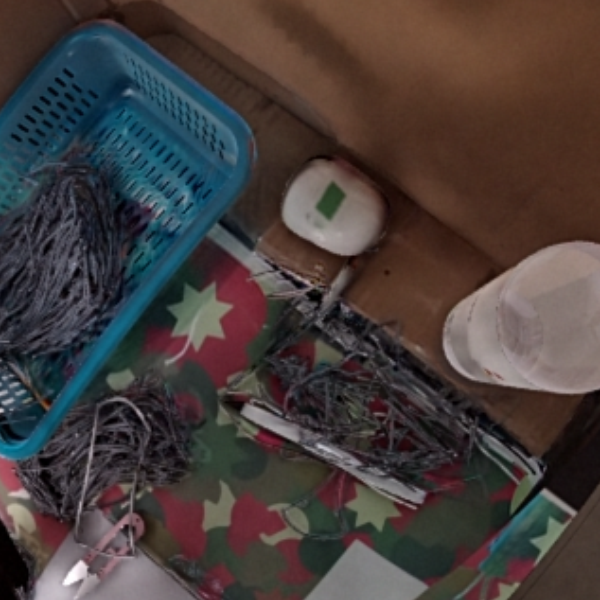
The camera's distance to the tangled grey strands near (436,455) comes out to thirty-seven centimetres.
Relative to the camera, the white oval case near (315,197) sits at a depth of thirty-seven centimetres.
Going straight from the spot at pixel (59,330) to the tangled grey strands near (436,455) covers thirty centimetres.
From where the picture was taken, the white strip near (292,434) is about thirty-nine centimetres away.
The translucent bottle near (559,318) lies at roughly seventeen centimetres from the camera.
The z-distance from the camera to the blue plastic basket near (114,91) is forty-three centimetres.
